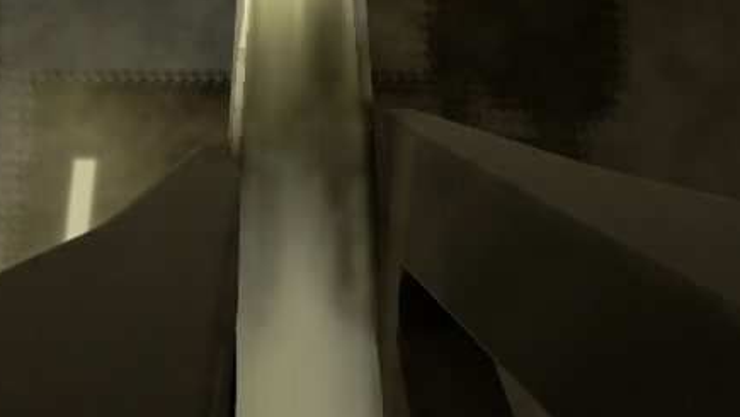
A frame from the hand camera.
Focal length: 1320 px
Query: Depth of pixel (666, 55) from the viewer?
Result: Pixel (666, 55) sits 33.0 centimeters from the camera.
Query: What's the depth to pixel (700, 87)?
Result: The depth at pixel (700, 87) is 32.7 centimeters.
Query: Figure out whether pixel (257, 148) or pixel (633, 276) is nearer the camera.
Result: Looking at pixel (633, 276) and pixel (257, 148), what sits nearer the lens is pixel (633, 276).
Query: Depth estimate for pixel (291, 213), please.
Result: The z-distance from the camera to pixel (291, 213) is 9.9 centimeters.
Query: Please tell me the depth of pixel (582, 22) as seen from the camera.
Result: The z-distance from the camera to pixel (582, 22) is 33.5 centimeters.
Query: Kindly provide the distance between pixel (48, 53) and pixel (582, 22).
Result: The direct distance between pixel (48, 53) and pixel (582, 22) works out to 13.8 centimeters.
